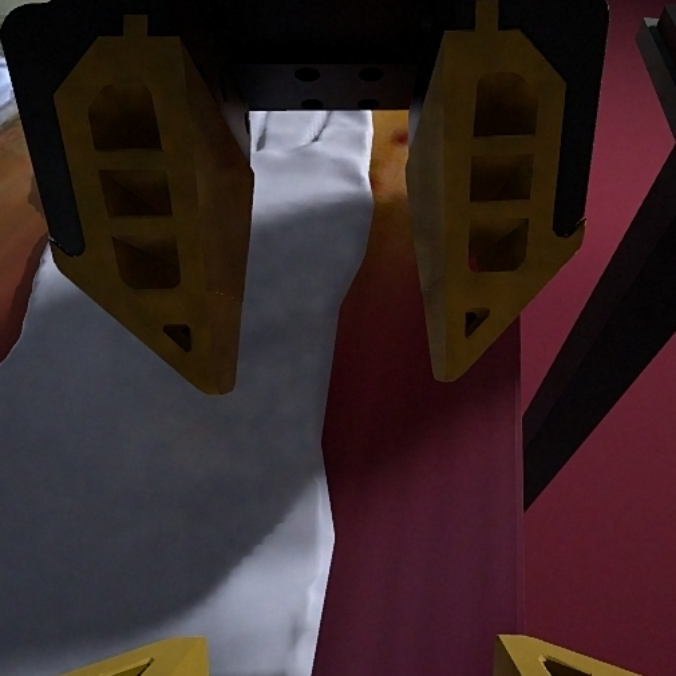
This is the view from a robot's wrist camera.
point (493, 154) camera range	76 mm
foreground pick, point (236, 537) vs point (465, 362)	point (465, 362)
point (493, 154) ↔ point (102, 133) distance	66 mm
